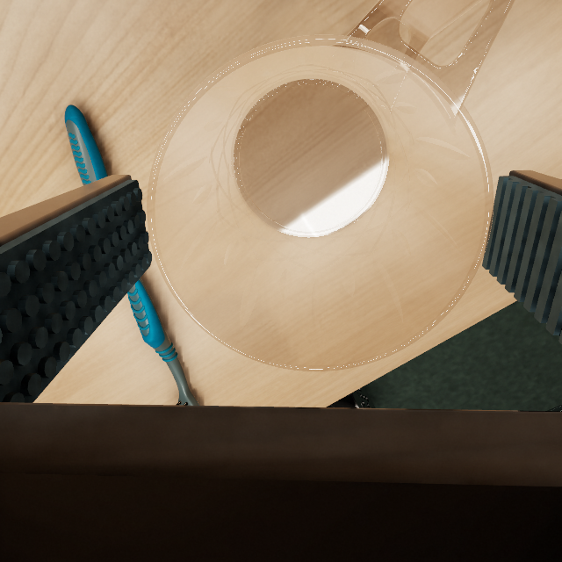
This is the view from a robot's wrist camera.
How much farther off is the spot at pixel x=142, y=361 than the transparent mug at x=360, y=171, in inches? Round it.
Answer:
2
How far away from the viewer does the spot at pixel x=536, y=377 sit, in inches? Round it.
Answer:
39
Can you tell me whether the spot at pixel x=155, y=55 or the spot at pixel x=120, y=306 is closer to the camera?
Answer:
spot at pixel x=155, y=55
